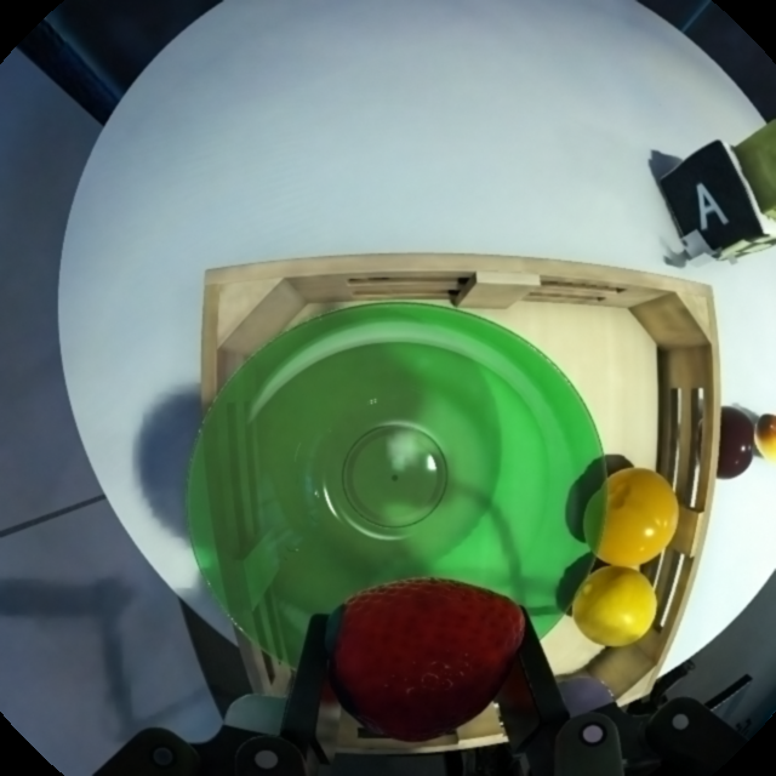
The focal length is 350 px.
depth reading for the yellow lemon seen at <622, 621> = 13.6 cm
horizontal and vertical gripper correction for the yellow lemon seen at <622, 621> = Right by 12.7 cm / down by 7.6 cm
